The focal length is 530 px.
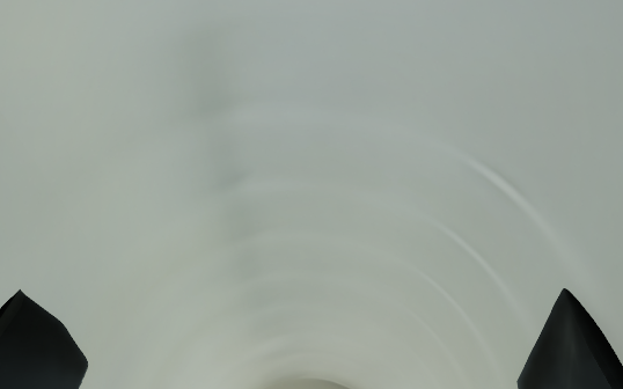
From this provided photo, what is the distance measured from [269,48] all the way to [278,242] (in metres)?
0.044

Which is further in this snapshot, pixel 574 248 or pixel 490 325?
pixel 490 325

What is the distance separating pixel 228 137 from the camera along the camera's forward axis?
0.072m

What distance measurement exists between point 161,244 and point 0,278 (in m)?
0.028

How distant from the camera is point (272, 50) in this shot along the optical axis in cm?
6.1

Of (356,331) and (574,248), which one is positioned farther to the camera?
(356,331)

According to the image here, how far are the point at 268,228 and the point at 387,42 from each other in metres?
0.044

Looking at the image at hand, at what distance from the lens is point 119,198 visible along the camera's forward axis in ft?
0.225

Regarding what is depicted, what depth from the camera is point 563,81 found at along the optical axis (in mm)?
48

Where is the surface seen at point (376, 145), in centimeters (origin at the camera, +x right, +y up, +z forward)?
(0.9, 0.7, 7.2)

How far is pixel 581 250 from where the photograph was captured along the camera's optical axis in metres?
0.054

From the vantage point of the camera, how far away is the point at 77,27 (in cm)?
5.0

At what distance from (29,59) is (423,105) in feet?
0.136

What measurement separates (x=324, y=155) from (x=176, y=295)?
0.129 ft

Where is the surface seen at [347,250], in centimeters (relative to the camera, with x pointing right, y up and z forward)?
(0.7, -1.0, 9.8)

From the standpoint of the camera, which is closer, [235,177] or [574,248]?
[574,248]

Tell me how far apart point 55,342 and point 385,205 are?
4.9cm

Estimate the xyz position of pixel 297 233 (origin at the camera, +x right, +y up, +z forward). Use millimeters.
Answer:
(-3, -7, 95)

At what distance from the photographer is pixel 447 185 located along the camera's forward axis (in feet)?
0.231

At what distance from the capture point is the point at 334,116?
0.228 feet

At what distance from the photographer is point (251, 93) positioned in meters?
0.066

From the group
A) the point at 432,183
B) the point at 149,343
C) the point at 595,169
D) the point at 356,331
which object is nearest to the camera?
the point at 595,169

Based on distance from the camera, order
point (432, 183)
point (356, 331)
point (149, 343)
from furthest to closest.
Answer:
1. point (356, 331)
2. point (149, 343)
3. point (432, 183)
